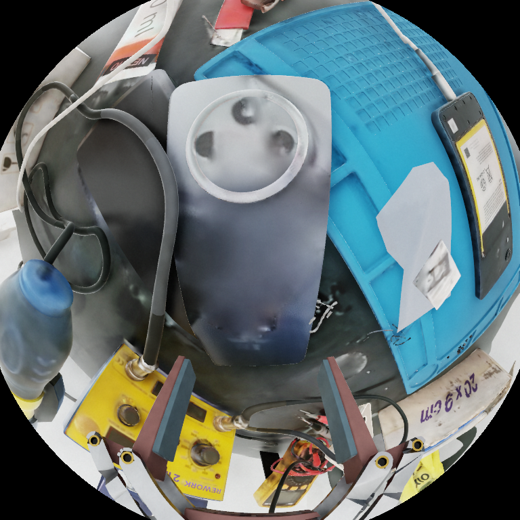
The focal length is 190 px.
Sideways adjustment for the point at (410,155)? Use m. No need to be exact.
0.09 m to the right

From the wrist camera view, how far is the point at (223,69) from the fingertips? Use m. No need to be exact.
0.17 m

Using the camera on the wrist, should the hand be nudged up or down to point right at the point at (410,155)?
Up

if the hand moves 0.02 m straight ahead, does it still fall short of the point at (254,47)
No

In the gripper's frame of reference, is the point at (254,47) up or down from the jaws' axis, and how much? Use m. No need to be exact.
0.18 m up

